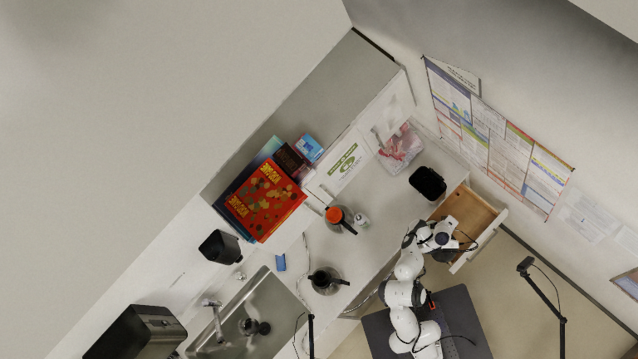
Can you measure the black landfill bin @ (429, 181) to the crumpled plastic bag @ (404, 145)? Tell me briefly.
Around 0.25 m, point to point.
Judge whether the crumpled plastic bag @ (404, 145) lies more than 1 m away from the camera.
Yes
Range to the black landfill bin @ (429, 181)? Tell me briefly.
3.28 m from the camera.
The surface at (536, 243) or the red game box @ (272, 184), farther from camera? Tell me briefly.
The surface at (536, 243).
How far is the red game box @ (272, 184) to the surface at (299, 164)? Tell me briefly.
Close to 0.14 m.
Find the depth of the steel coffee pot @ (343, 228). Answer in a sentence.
The depth is 3.25 m.
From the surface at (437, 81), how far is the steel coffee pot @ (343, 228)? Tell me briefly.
roughly 1.21 m
